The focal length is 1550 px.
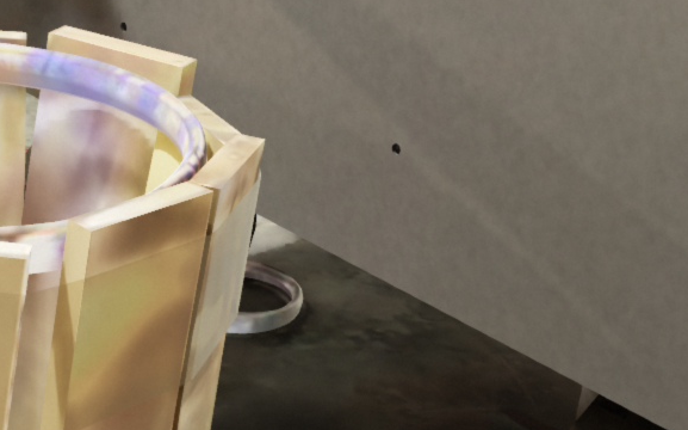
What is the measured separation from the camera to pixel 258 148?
0.48 m

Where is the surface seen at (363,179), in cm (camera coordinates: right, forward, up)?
(0.7, 62.4, 1.4)

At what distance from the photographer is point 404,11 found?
59.1 cm

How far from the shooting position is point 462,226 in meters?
0.59

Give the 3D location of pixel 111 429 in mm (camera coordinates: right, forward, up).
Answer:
(-68, 447, -62)

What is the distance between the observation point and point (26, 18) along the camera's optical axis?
2.508 ft

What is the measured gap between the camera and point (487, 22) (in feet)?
1.85

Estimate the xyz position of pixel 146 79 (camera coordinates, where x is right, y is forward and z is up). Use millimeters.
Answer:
(-67, 524, 46)

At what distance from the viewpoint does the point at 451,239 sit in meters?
0.60

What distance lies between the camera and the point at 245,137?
1.587 feet

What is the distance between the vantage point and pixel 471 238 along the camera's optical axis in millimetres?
590

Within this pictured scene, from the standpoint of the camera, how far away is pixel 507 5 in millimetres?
557
